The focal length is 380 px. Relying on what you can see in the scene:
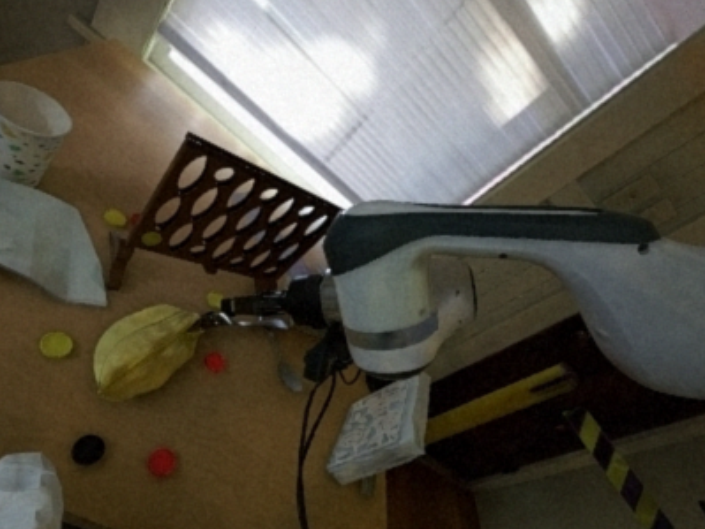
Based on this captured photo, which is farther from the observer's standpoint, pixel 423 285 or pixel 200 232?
pixel 200 232

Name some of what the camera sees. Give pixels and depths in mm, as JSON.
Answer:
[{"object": "white block", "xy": [400, 430], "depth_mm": 541}, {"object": "white cup", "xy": [23, 121], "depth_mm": 489}, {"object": "white tissue", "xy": [48, 239], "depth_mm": 460}, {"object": "brown game rack", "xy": [202, 184], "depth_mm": 473}]

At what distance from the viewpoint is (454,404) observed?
1.729 meters

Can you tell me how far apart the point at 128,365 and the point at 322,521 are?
0.357 metres

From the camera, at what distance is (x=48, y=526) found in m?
0.161

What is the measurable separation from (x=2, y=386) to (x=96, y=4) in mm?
950

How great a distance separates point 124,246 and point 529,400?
3.106 ft

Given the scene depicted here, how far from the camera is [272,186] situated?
514 mm

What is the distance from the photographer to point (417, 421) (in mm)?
549

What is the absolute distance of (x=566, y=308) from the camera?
1.335 metres

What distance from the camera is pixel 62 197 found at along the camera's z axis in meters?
0.531

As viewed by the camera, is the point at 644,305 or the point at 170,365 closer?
the point at 644,305

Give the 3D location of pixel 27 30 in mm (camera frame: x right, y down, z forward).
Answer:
(-822, -575, 927)

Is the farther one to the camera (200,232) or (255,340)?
(255,340)

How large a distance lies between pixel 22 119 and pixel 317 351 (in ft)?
1.651

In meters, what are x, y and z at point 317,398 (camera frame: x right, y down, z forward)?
(-0.071, 0.248, 0.661)

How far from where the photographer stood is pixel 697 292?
27.1 cm

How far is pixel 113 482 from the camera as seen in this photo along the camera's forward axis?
363 millimetres
